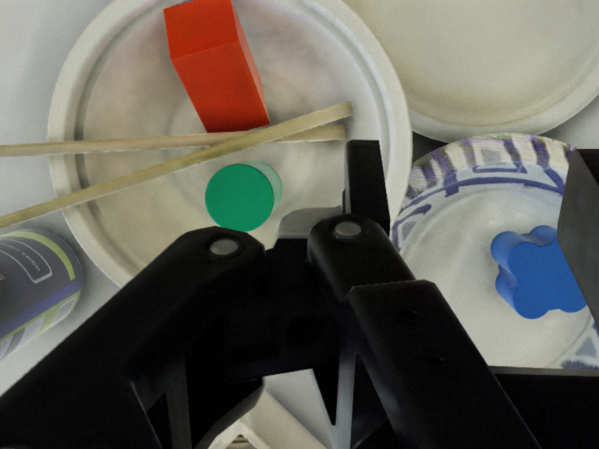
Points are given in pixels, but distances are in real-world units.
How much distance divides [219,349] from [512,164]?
0.282m

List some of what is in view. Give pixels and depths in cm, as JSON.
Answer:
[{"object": "wooden chopsticks", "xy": [163, 143], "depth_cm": 36.8}, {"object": "red block", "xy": [192, 37], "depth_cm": 34.7}, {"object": "green cylinder block", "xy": [257, 198], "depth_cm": 35.4}, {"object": "chopstick", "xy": [325, 117], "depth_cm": 38.8}]

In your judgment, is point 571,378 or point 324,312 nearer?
point 571,378

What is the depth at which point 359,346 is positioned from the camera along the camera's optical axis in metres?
0.100

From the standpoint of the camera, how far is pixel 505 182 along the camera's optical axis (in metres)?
0.400

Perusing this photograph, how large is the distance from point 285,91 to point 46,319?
154mm

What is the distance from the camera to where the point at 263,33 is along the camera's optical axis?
1.304ft

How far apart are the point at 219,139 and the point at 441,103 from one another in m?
0.109

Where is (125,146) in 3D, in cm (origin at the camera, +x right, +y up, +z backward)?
(-7.5, 3.4, -36.2)

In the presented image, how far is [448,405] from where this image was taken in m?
0.083

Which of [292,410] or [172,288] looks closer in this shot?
[172,288]

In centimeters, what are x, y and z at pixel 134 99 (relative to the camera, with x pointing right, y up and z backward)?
(-7.9, 6.0, -40.1)

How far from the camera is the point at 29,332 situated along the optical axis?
1.167 ft

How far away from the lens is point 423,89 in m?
0.403

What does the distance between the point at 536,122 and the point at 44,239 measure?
0.241 metres

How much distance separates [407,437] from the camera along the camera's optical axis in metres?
0.083

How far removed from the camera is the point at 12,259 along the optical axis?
1.163 feet
